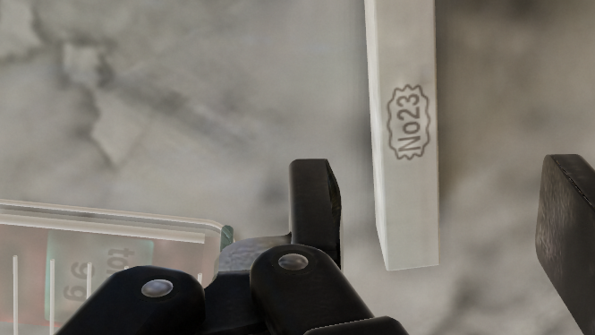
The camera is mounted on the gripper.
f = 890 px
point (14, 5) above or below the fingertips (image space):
above
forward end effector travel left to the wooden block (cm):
3
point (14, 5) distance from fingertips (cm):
11
